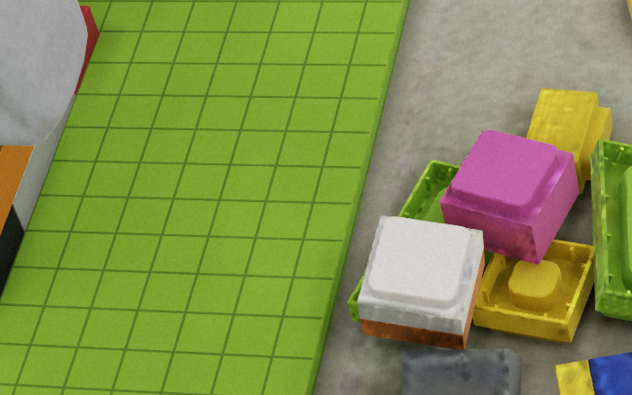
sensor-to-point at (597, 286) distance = 66 cm
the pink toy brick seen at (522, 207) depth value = 66 cm
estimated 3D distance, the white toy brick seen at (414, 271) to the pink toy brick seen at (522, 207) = 4 cm
